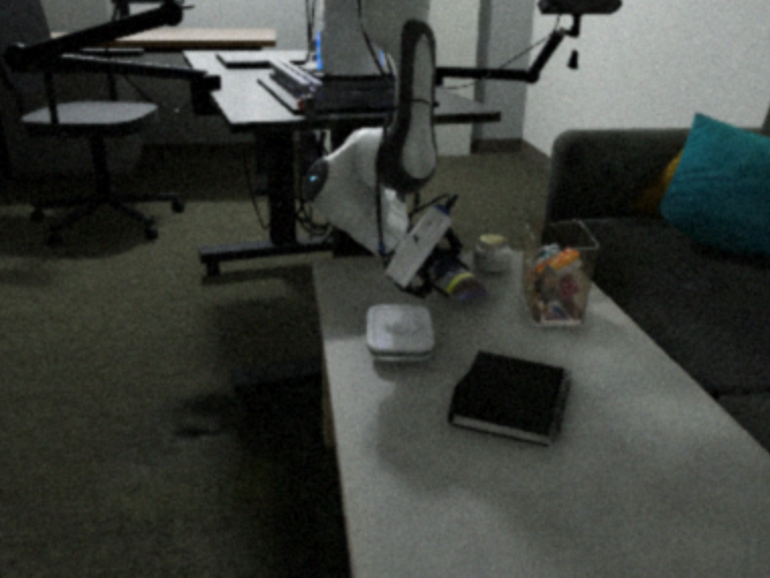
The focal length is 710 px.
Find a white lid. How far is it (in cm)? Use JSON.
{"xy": [392, 343], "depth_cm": 111.8}
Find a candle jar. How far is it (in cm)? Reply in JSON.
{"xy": [487, 254], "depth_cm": 145.1}
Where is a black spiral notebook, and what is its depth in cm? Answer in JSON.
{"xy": [501, 396], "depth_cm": 99.6}
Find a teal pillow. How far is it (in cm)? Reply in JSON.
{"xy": [754, 175], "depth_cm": 159.6}
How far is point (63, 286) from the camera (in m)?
2.471
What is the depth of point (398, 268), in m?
1.151
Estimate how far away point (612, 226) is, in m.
1.785
